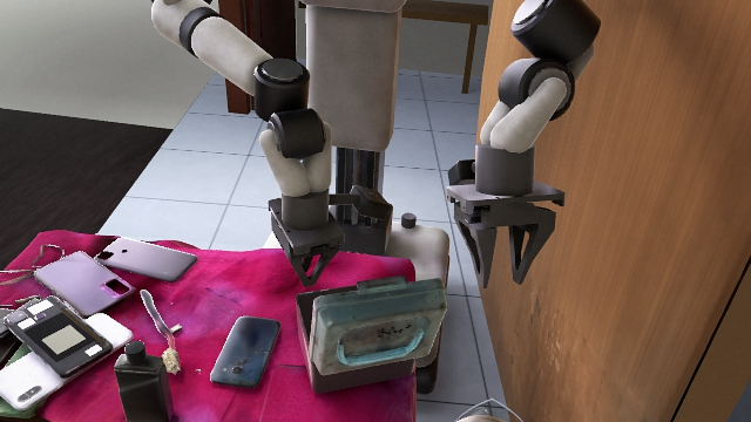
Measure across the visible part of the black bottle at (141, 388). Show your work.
Real span ~ 5.6 cm
Edge pixels: (118, 393), (168, 383)
Span in pixels = sqrt((168 - 118)**2 + (393 - 383)**2) = 51 px
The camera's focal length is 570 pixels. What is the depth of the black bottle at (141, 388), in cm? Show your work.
Depth = focal length * real span / span in pixels = 570 * 5.6 / 51 = 62.6 cm
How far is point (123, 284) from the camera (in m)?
0.884
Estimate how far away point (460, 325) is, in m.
1.514
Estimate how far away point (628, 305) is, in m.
0.683
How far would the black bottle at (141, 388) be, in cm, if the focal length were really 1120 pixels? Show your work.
Depth = focal length * real span / span in pixels = 1120 * 5.6 / 51 = 123.0 cm
